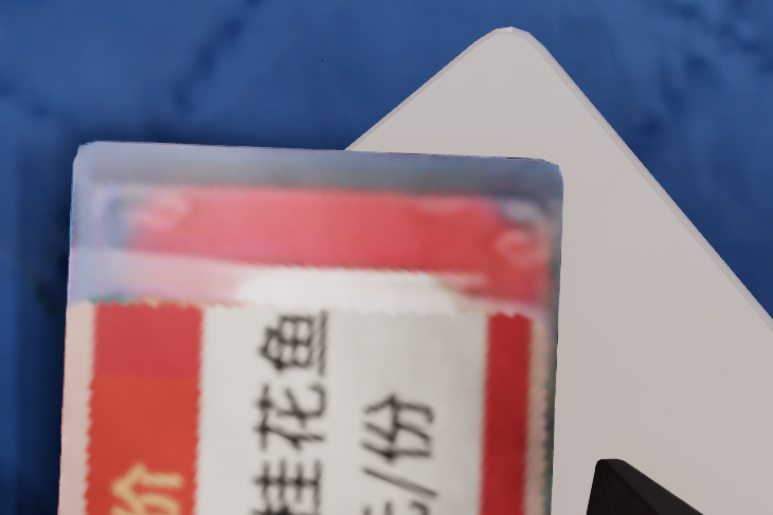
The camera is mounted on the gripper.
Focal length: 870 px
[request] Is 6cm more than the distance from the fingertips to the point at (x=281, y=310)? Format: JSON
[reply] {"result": true}
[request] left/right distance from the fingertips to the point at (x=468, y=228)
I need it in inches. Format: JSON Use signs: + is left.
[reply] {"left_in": -0.9}
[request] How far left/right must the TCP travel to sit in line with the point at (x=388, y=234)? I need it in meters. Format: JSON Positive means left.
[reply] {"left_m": -0.013}
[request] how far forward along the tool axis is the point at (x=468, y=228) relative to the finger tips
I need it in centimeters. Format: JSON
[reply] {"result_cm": 1.1}
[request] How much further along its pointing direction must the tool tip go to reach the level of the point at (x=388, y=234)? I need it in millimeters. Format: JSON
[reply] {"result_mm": 11}
